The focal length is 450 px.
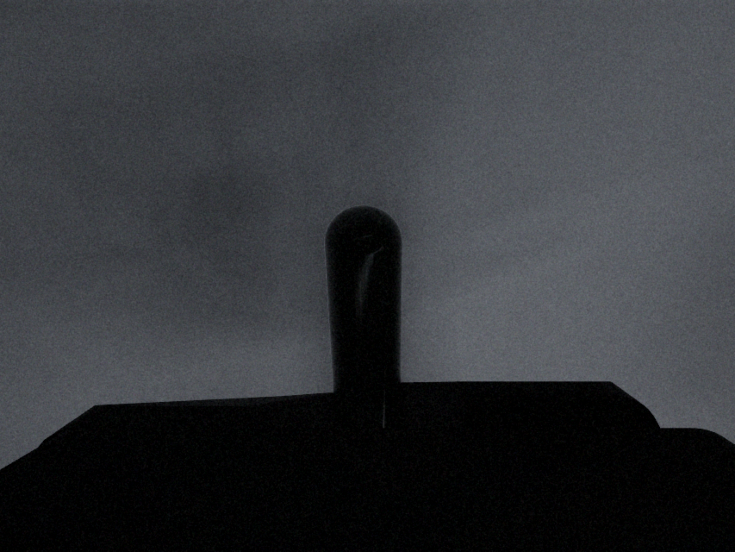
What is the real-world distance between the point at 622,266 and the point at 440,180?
73 millimetres

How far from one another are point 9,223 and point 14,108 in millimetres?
32

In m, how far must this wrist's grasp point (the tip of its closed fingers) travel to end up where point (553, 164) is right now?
0.091

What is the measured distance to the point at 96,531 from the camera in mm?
35

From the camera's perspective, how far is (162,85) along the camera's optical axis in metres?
0.116

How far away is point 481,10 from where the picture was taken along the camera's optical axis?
0.115 metres

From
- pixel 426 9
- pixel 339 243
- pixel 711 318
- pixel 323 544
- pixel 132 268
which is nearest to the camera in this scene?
pixel 323 544

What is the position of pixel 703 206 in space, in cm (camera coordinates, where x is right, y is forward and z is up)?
(11.0, 14.5, 2.3)

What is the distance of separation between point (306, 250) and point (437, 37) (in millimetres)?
70

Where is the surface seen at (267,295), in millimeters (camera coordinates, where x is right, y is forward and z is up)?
(-32, 145, -6)

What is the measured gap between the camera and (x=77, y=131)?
11.9 centimetres

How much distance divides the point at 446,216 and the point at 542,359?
0.231ft

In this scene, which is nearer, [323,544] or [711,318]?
[323,544]

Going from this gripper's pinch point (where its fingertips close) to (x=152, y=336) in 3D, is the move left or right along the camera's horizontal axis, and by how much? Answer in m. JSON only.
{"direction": "left", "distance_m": 0.070}

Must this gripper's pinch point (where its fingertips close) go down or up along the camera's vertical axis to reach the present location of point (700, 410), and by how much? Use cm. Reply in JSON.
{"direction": "down", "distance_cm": 2.0}

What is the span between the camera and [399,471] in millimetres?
39

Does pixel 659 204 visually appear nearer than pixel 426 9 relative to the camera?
No

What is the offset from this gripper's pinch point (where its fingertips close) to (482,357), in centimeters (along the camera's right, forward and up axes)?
(4.3, 4.2, 0.7)

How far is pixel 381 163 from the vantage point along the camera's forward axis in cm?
13.0

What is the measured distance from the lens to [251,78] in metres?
0.117

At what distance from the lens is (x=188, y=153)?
124 millimetres

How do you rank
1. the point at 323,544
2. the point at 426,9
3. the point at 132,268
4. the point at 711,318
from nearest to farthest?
the point at 323,544 < the point at 426,9 < the point at 132,268 < the point at 711,318

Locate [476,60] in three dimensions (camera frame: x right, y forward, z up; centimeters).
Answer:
(2.9, 12.0, 5.8)

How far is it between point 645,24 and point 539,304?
3.44 inches

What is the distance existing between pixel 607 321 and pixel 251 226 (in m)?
0.129

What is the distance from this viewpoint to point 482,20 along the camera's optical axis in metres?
0.116
